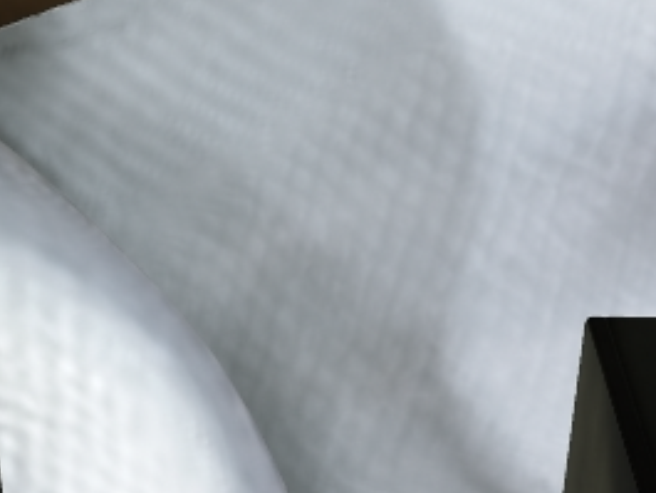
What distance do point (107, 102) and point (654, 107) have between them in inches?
4.56

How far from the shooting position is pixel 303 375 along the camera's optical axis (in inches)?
12.59

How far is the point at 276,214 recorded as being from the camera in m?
0.334

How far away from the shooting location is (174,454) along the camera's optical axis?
0.291m

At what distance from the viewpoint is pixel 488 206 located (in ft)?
1.046

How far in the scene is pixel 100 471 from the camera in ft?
0.985

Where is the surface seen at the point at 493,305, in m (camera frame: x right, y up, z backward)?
(0.032, -0.012, -0.309)

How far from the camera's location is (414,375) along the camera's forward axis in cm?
31.0

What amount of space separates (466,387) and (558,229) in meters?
0.036

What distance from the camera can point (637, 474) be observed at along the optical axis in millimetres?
104

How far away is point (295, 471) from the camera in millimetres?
316

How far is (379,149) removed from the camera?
330mm

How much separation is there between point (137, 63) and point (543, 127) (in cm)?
8.8

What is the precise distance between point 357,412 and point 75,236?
0.067 metres

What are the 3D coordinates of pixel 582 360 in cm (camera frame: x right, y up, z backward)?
(2.0, -0.9, -12.4)

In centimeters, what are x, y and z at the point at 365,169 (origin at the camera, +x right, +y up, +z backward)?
(0.8, 1.6, -33.0)
